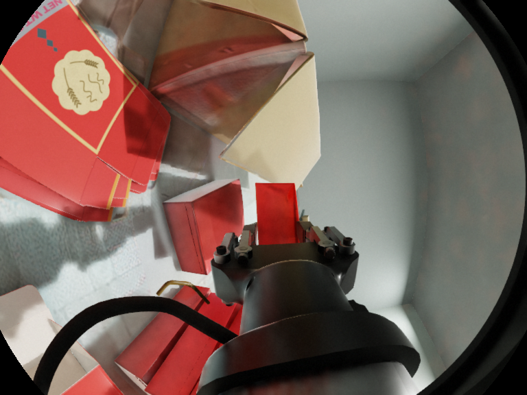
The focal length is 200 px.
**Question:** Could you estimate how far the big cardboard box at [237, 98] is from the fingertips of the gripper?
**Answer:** It's 16.3 centimeters.

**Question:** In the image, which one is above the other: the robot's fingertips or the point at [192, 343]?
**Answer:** The robot's fingertips appear above the point at [192, 343] in the image.

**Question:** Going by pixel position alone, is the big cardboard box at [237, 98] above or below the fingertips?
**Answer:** In the photo, the big cardboard box at [237, 98] is above the fingertips.

